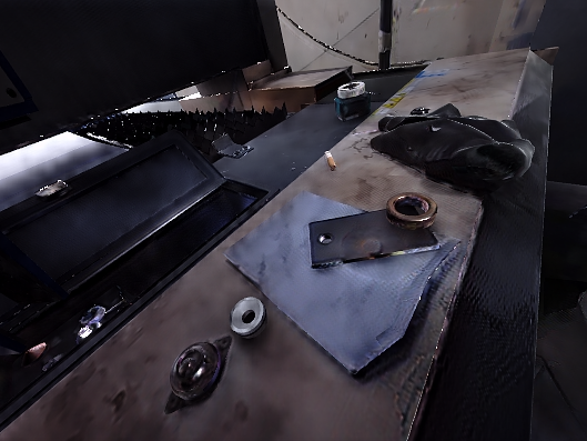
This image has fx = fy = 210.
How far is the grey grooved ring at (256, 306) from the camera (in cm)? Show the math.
True span ~ 2.6 cm
Edge pixels: (235, 304), (262, 330)
Span in the image = sqrt((262 - 235)**2 + (330 - 304)**2) = 37 px
Distance from the camera = focal length * true span / span in the image = 210 * 2.6 / 37 = 14.8 cm
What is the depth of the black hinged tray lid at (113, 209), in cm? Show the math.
True span ~ 13.4 cm
Edge pixels: (86, 171), (138, 244)
Span in the image = sqrt((138 - 86)**2 + (244 - 171)**2) = 90 px
Distance from the camera = focal length * true span / span in the image = 210 * 13.4 / 90 = 31.3 cm
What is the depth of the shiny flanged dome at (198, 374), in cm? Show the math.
True span ~ 3.0 cm
Edge pixels: (172, 367), (219, 381)
Span in the image = sqrt((219 - 172)**2 + (381 - 367)**2) = 49 px
Distance from the camera = focal length * true span / span in the image = 210 * 3.0 / 49 = 12.9 cm
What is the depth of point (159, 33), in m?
0.569
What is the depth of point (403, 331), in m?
0.119
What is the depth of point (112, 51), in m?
0.513
